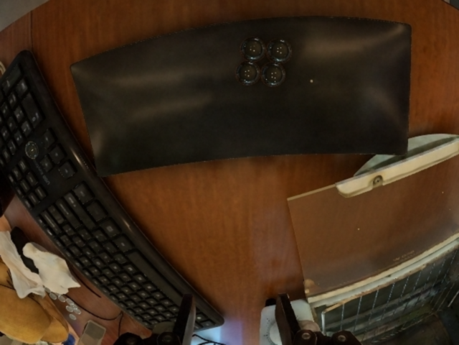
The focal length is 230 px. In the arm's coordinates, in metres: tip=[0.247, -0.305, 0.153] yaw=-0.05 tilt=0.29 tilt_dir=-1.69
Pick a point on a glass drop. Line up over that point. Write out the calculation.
Glass drop: at (281, 51)
Where the gripper would land: (235, 219)
Offset right in the image: about 0.029 m
Offset up in the image: about 0.156 m
Image right, in the arm's axes = (cos(yaw), sin(yaw)) = (cos(-0.05), sin(-0.05)) = (0.999, -0.050)
Image up, in the arm's axes = (-sin(yaw), cos(yaw)) = (0.050, 0.999)
Move = offset right * image right + offset up * image up = 0.029 * (0.999, -0.050) + 0.156 * (0.050, 0.999) = (0.037, 0.154) m
Target = tip + move = (0.247, -0.305) + (0.037, 0.154) = (0.284, -0.151) m
Distance to move = sqrt(0.037^2 + 0.154^2) = 0.158 m
Already lined up (within 0.02 m)? 0.158 >= 0.02, so no
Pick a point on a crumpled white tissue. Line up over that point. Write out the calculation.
Crumpled white tissue: at (29, 282)
Where the gripper would land: (235, 219)
Offset right in the image: about -0.390 m
Offset up in the image: about -0.173 m
Image right, in the arm's axes = (cos(yaw), sin(yaw)) = (cos(-0.05), sin(-0.05)) = (0.999, -0.050)
Image up, in the arm's axes = (-sin(yaw), cos(yaw)) = (0.050, 0.999)
Move = offset right * image right + offset up * image up = -0.390 * (0.999, -0.050) + (-0.173) * (0.050, 0.999) = (-0.398, -0.153) m
Target = tip + move = (0.247, -0.305) + (-0.398, -0.153) = (-0.151, -0.458) m
Distance to move = sqrt((-0.398)^2 + (-0.153)^2) = 0.426 m
Already lined up (within 0.02 m)? 0.426 >= 0.02, so no
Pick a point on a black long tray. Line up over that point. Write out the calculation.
Black long tray: at (145, 85)
Where the gripper would land: (235, 219)
Offset right in the image: about -0.072 m
Offset up in the image: about 0.133 m
Image right, in the arm's axes = (cos(yaw), sin(yaw)) = (cos(-0.05), sin(-0.05)) = (0.999, -0.050)
Image up, in the arm's axes = (-sin(yaw), cos(yaw)) = (0.050, 0.999)
Move = offset right * image right + offset up * image up = -0.072 * (0.999, -0.050) + 0.133 * (0.050, 0.999) = (-0.065, 0.136) m
Target = tip + move = (0.247, -0.305) + (-0.065, 0.136) = (0.182, -0.169) m
Distance to move = sqrt((-0.065)^2 + 0.136^2) = 0.151 m
Already lined up (within 0.02 m)? 0.151 >= 0.02, so no
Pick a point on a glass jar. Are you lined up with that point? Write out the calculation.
Glass jar: at (92, 334)
Where the gripper would land: (235, 219)
Offset right in the image: about -0.301 m
Offset up in the image: about -0.324 m
Image right, in the arm's axes = (cos(yaw), sin(yaw)) = (cos(-0.05), sin(-0.05)) = (0.999, -0.050)
Image up, in the arm's axes = (-sin(yaw), cos(yaw)) = (0.050, 0.999)
Move = offset right * image right + offset up * image up = -0.301 * (0.999, -0.050) + (-0.324) * (0.050, 0.999) = (-0.317, -0.309) m
Target = tip + move = (0.247, -0.305) + (-0.317, -0.309) = (-0.070, -0.614) m
Distance to move = sqrt((-0.317)^2 + (-0.309)^2) = 0.443 m
Lined up (within 0.02 m)? 0.443 >= 0.02, so no
